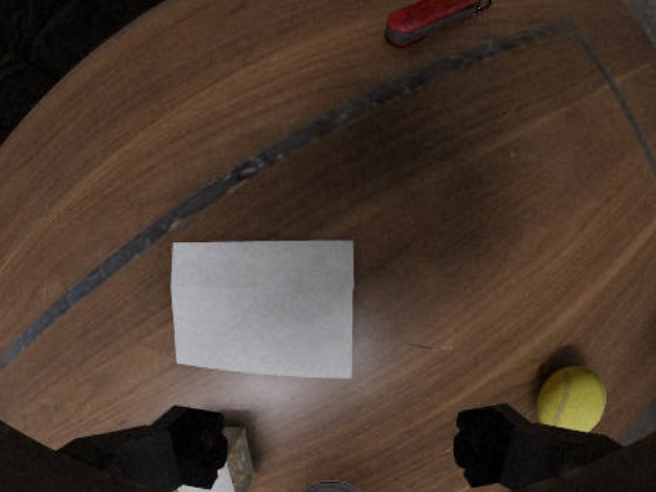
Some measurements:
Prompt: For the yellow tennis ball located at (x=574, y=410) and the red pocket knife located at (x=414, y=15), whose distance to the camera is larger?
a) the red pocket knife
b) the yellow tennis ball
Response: a)

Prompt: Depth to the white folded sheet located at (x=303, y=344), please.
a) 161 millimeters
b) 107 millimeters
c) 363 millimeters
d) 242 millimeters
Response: d)

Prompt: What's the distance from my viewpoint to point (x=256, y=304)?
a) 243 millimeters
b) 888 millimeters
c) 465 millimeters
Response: a)

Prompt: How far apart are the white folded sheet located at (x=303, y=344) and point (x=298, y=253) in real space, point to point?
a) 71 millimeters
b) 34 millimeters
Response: a)

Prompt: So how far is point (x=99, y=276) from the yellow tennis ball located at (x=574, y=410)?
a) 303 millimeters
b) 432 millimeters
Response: b)

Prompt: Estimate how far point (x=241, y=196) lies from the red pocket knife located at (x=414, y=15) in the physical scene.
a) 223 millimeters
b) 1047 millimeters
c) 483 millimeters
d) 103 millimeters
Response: a)

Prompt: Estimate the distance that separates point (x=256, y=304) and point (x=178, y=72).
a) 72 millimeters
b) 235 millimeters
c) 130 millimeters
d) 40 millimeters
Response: b)

